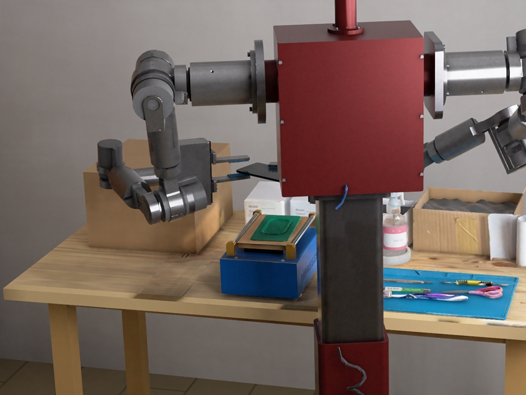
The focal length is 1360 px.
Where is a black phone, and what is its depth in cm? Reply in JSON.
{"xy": [259, 170], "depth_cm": 300.6}
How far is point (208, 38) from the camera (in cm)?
415.1
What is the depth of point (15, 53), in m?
4.357
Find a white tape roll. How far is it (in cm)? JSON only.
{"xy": [397, 260], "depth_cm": 311.4}
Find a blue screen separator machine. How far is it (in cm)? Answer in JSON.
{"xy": [248, 273], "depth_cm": 293.2}
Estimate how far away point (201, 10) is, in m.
4.130
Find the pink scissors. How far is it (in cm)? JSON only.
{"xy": [490, 291], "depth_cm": 292.2}
